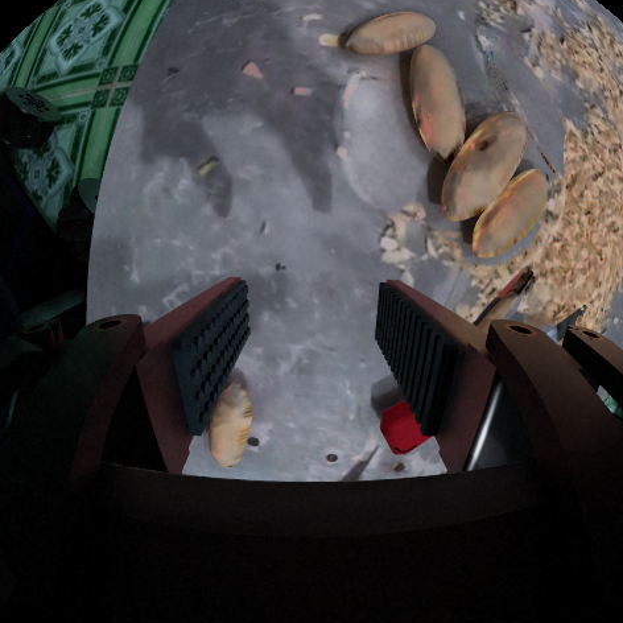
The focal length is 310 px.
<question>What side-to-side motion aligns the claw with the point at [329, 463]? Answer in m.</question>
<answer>Right by 0.01 meters</answer>
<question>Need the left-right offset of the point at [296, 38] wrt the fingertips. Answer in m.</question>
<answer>Left by 0.01 meters</answer>
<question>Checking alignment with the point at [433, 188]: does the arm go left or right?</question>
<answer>Right</answer>
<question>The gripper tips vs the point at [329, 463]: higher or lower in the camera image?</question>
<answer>Higher</answer>
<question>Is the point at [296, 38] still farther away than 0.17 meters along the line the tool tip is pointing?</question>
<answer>No</answer>
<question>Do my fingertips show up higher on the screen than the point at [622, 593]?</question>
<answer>Yes</answer>
